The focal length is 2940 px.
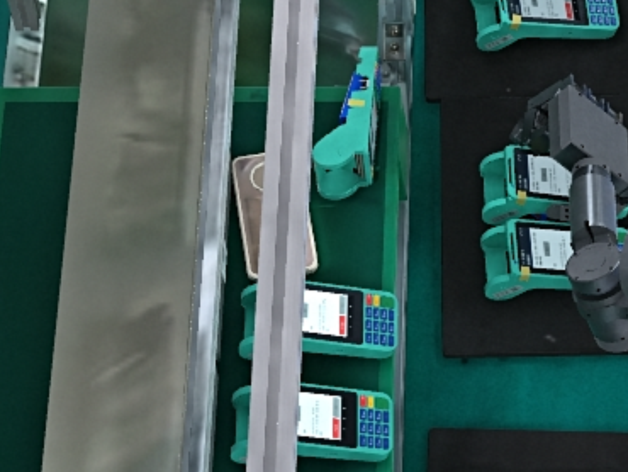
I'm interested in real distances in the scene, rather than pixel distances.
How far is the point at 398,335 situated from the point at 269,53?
43.1cm

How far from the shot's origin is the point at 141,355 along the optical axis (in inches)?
124.33

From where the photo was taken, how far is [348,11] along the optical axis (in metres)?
3.625

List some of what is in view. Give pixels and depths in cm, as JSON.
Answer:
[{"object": "teal payment terminal", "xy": [547, 247], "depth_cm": 336.1}]

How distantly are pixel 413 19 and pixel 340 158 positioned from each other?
38.9cm

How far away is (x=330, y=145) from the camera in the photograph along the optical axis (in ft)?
10.827

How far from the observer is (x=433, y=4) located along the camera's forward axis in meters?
3.605

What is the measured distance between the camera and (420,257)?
3.433m

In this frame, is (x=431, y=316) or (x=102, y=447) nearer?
(x=102, y=447)

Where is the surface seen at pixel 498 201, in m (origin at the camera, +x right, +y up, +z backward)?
(0.213, 0.040, -3.400)

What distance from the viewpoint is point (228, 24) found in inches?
132.97

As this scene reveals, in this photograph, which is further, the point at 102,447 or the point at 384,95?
the point at 384,95

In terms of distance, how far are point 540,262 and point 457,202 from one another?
6.10 inches

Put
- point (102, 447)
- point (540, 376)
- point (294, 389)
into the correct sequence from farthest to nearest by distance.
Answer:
1. point (540, 376)
2. point (102, 447)
3. point (294, 389)

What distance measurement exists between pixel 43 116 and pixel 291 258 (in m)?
1.467

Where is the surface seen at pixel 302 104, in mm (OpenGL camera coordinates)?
(-8, 93, -2073)

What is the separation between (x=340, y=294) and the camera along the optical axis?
3241 millimetres

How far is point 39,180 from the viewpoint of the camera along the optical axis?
3389 millimetres
